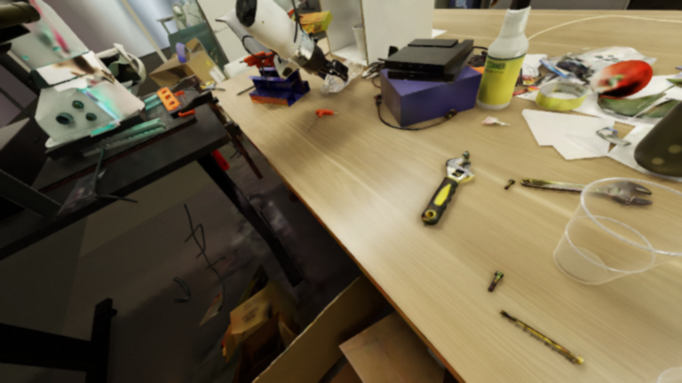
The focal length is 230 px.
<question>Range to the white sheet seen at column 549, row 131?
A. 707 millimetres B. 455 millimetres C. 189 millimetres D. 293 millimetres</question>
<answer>B.</answer>
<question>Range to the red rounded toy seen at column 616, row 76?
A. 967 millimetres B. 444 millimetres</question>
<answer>B.</answer>
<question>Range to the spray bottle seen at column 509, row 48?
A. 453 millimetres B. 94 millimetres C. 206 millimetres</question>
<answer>A.</answer>
